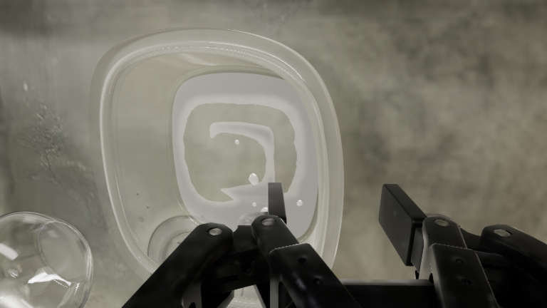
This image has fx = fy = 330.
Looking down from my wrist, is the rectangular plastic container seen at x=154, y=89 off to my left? Yep
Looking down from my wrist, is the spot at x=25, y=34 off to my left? Yep
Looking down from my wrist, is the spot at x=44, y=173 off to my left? Yep
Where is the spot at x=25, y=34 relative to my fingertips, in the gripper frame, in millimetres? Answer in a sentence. You'd move 247 mm left, 83 mm up and 161 mm forward.
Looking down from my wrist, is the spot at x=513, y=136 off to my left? Nope
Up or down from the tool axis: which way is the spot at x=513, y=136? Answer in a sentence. In gripper coordinates, the vertical direction toward the spot at x=513, y=136 is up.
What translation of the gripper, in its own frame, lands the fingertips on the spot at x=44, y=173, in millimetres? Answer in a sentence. The hand-frame displacement from the fingertips to the spot at x=44, y=173 is 259 mm left, 49 mm down and 163 mm forward.
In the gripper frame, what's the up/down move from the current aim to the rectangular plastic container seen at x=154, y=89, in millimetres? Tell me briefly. Just 44 mm up.
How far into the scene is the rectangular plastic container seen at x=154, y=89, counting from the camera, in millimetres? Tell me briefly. Looks like 241 mm.
